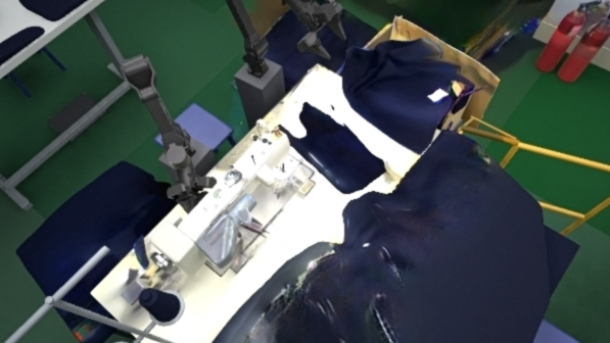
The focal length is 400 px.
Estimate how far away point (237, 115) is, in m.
2.41
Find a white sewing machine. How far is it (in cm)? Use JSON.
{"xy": [209, 223], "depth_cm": 112.1}
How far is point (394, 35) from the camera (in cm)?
168.8
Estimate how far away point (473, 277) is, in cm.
111.8
